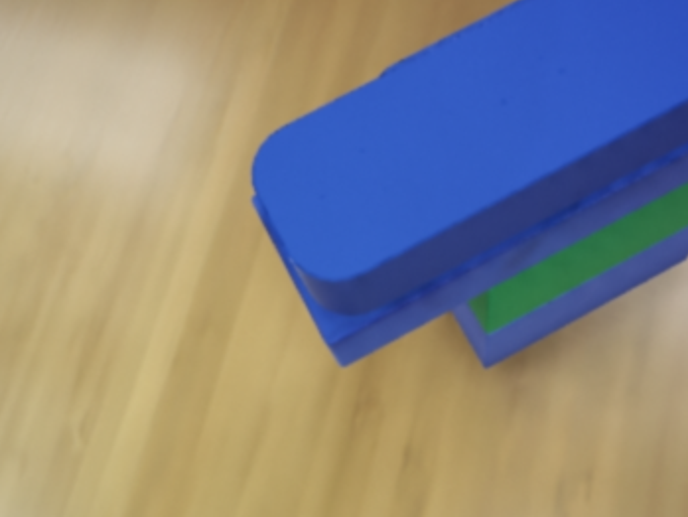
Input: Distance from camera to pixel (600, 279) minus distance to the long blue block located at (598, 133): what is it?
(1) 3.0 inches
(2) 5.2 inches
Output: 1
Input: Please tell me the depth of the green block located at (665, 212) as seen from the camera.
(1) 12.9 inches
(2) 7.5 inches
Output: 2
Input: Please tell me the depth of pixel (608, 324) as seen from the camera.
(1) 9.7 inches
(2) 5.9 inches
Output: 1
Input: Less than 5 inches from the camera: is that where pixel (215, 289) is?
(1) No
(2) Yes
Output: 1
